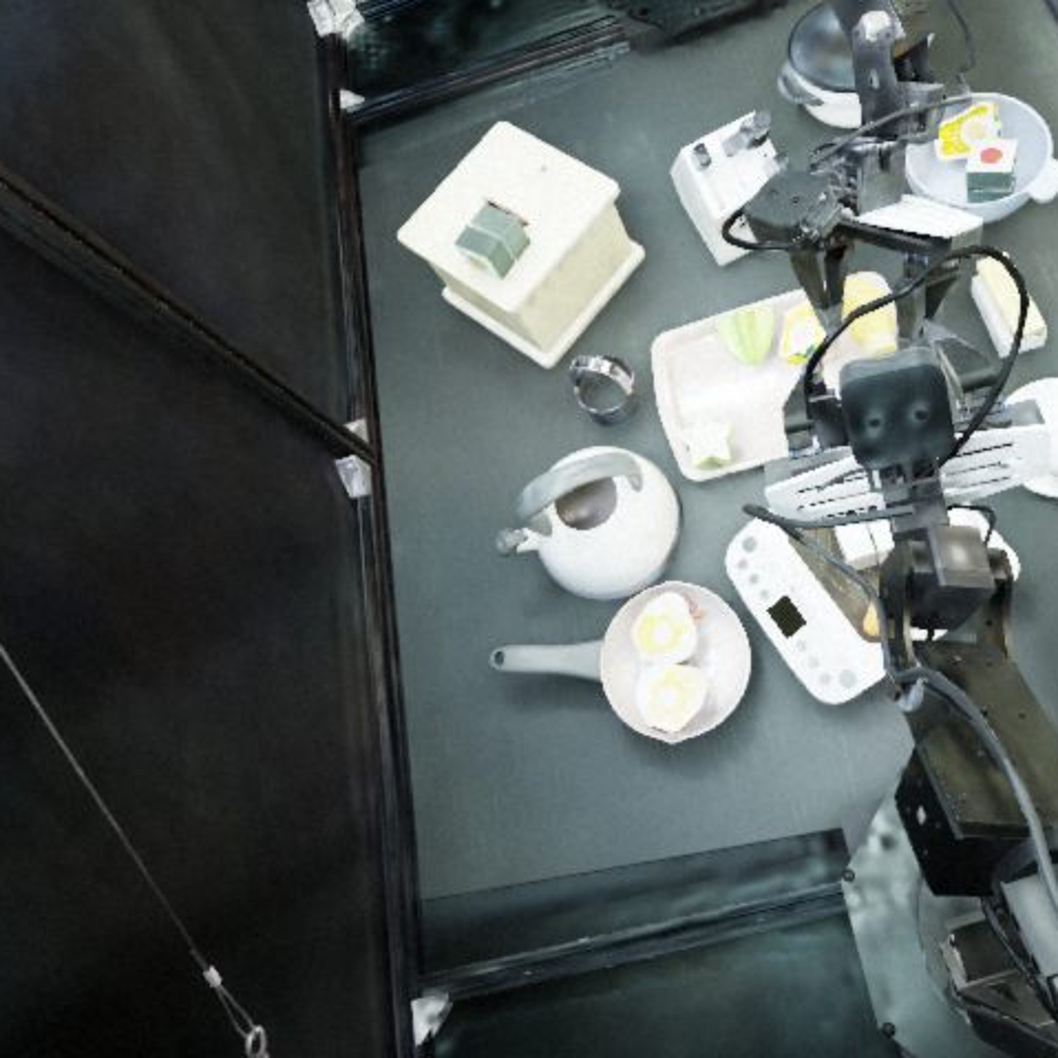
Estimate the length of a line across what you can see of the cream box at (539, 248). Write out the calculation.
Physical span ≈ 18.2 cm
Edges: (450, 174), (605, 302)
Span in pixels = sqrt((605 - 450)^2 + (302 - 174)^2) = 201 px
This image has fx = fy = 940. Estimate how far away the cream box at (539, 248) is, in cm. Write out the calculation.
Depth = focal length * physical span / span in pixels = 940 * 18.2 / 201 = 85.1 cm
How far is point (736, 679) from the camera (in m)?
0.724
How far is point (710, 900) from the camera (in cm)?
67.6
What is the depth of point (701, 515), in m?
0.791
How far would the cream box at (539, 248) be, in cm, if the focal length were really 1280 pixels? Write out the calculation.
Depth = focal length * physical span / span in pixels = 1280 * 18.2 / 201 = 115.9 cm
